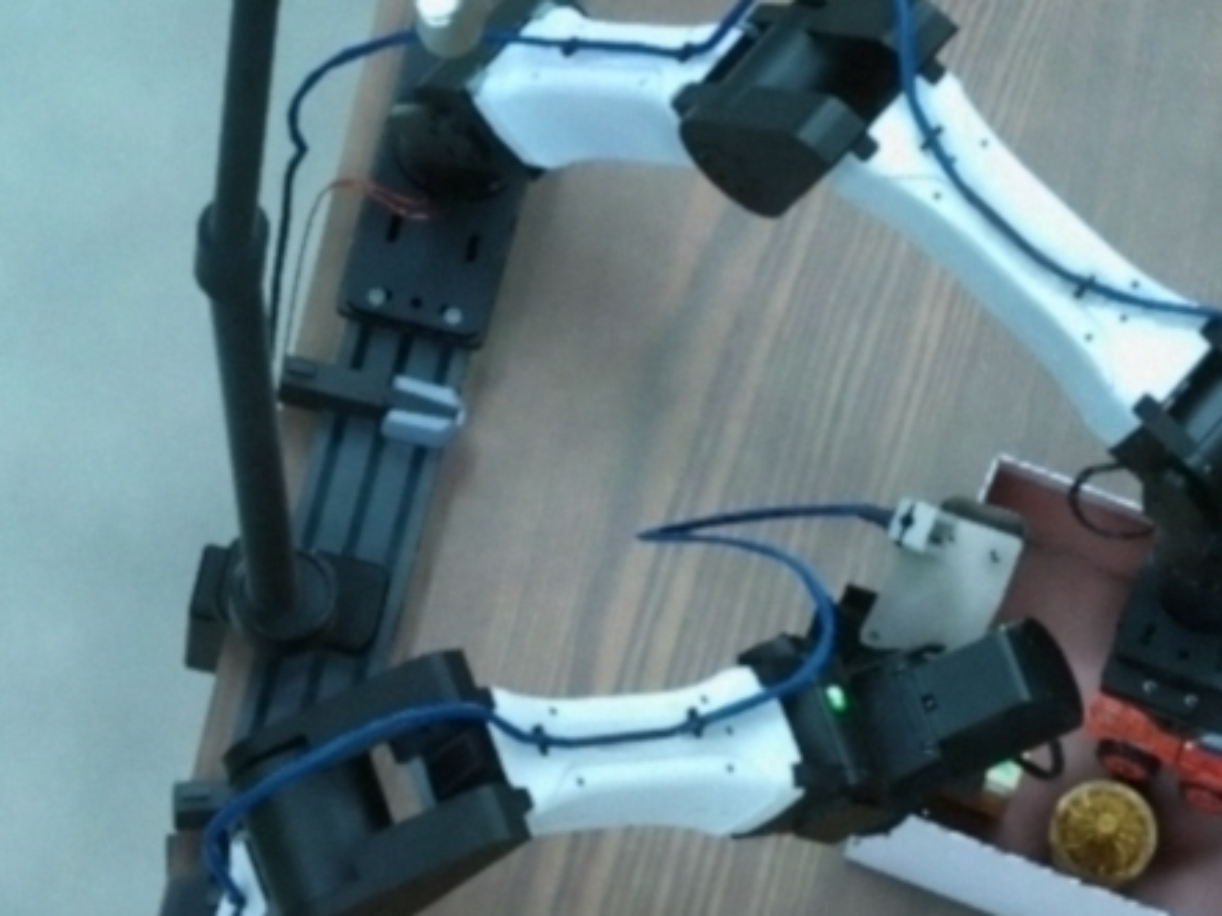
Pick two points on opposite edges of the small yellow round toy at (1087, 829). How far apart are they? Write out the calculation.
Physical size ≈ 5.1 cm
Opposite edges: (1051, 817), (1152, 851)
Size in pixels = √((1152 - 1051)² + (851 - 817)²) = 107 px
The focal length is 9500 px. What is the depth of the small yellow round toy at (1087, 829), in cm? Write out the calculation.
Depth = focal length × physical size / size in pixels = 9500 × 5.1 / 107 = 452.8 cm
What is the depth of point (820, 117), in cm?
421.3
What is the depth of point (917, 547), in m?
4.364
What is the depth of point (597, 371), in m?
4.632
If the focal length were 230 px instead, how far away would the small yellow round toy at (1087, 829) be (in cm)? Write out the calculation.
Depth = focal length × physical size / size in pixels = 230 × 5.1 / 107 = 11.0 cm
